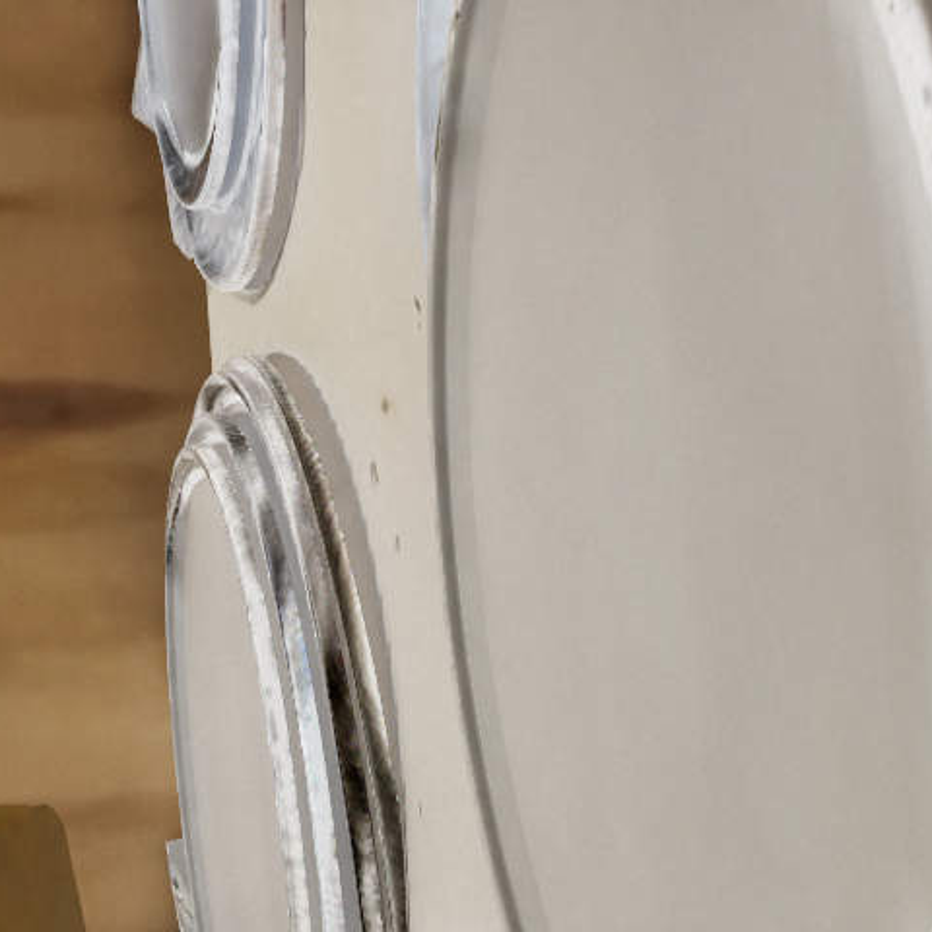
If the end effector travels 40 mm straight along where it's pointed, does it stop short of the spot at pixel (830, 532)? Reply YES or NO.
Answer:
YES.
The spot at pixel (626, 793): nearer than 80 mm to the end effector's fingertips? Reply YES or NO.
Answer:
NO.
gripper pushed 100 mm where it points... still short of the spot at pixel (911, 630)? Reply YES or NO.
Answer:
NO.
quick check: the spot at pixel (830, 532) left or right of the tool tip
Answer:
right
Which side of the fingers is the spot at pixel (911, 630) on, and how far over, in millimeters? Just the number. Positive means right.
Answer:
35
